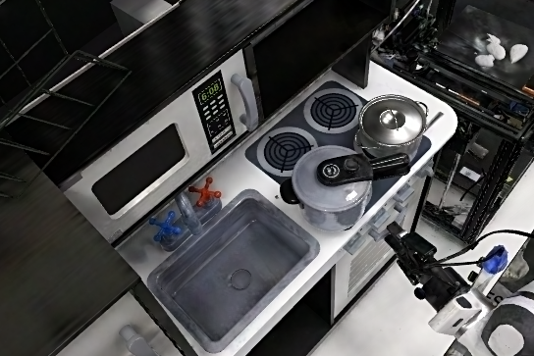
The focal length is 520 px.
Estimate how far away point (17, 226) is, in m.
0.527
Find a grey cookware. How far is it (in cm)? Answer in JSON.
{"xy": [316, 186], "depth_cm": 83.6}
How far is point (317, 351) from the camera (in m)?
1.297
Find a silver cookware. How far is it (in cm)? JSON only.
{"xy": [390, 129], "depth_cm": 92.9}
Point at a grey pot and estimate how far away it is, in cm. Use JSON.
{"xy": [337, 219], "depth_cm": 84.6}
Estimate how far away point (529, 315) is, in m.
0.776
